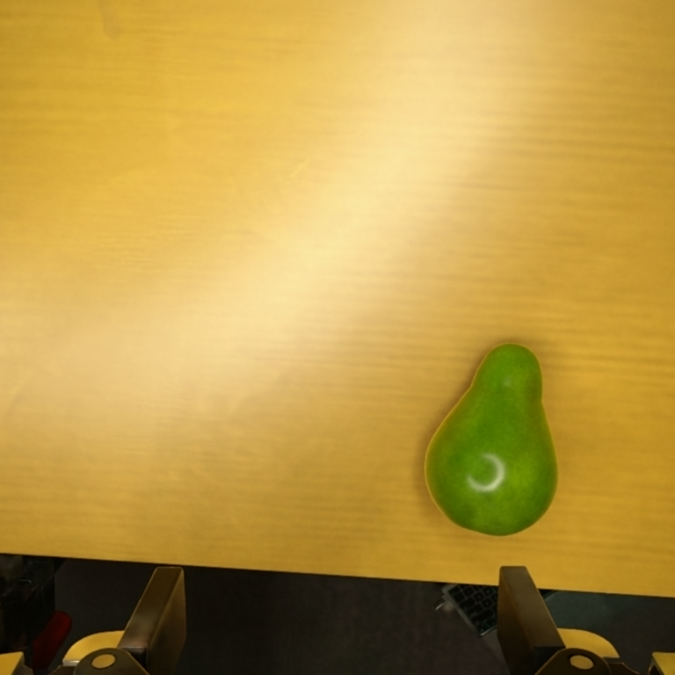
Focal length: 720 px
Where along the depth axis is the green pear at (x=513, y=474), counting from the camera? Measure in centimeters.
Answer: Somewhere near 33.5 cm.
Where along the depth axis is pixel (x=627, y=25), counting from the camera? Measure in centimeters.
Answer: Somewhere near 35.6 cm.
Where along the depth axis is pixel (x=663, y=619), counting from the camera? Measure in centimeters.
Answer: Somewhere near 123.3 cm.
